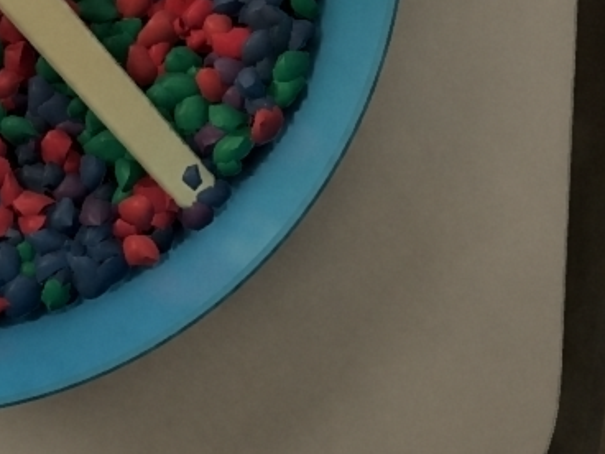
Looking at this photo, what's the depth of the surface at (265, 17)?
~0.608 m

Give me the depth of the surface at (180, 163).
~0.608 m

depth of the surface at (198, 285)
~0.591 m

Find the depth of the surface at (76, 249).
~0.611 m

